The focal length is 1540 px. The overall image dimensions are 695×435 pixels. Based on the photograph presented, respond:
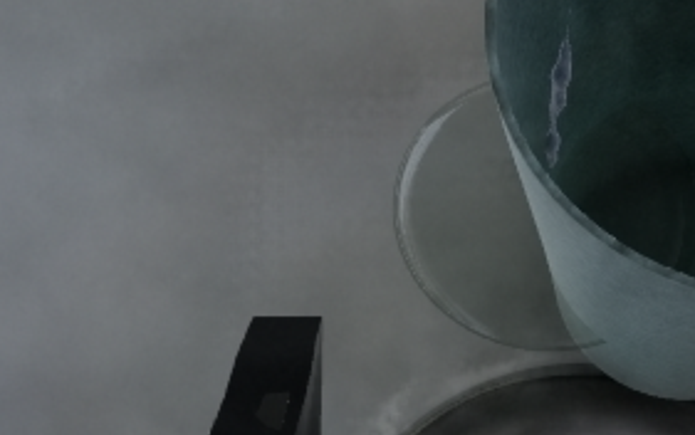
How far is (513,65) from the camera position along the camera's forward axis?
259mm

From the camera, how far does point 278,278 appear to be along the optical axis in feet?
1.153

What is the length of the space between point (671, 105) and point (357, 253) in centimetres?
7.9

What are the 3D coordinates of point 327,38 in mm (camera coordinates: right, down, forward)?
(-5, -43, 375)

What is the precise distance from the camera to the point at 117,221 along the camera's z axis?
0.358 meters

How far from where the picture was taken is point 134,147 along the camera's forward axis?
36.5 cm

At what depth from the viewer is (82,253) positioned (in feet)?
1.164

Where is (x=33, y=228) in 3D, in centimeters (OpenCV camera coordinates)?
(-7.1, 0.3, 35.8)

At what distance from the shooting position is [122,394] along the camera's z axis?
0.341m

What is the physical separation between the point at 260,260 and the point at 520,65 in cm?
10.7

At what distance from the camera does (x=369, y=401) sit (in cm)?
34.3

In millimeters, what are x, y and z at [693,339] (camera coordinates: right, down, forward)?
(58, 21, 257)

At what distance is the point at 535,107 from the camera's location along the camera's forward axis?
284mm

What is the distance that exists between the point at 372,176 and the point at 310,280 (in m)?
0.029

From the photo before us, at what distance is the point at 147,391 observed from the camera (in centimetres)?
34.1
